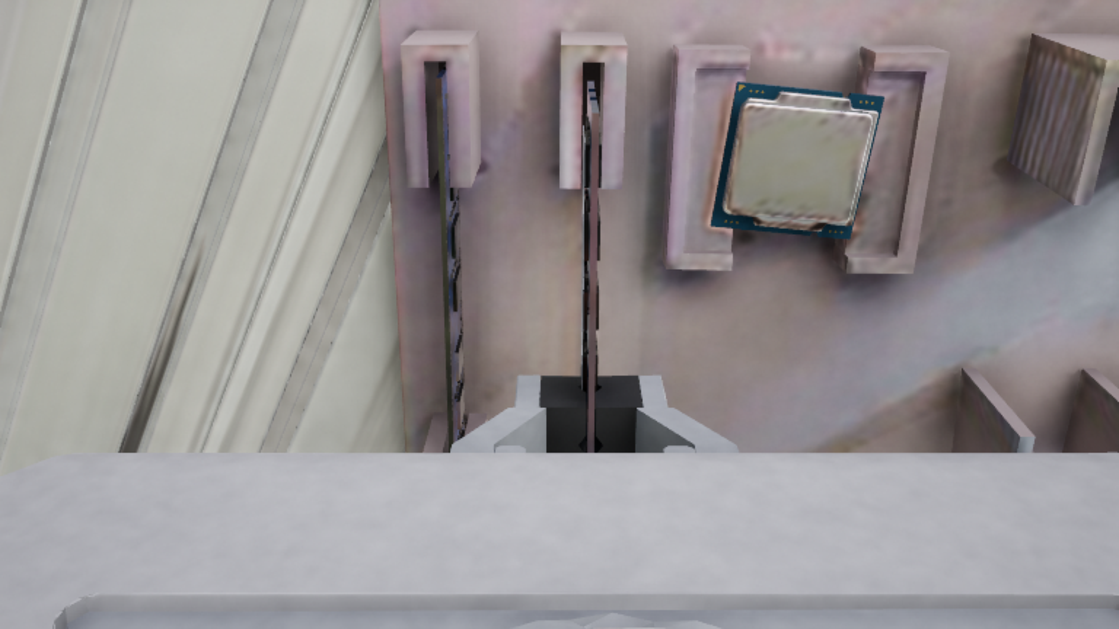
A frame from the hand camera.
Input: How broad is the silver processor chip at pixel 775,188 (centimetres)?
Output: 3.6
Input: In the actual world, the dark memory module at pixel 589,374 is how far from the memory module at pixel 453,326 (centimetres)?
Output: 6.9
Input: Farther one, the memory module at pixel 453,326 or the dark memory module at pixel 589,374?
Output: memory module
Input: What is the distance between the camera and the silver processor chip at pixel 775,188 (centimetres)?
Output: 25.1
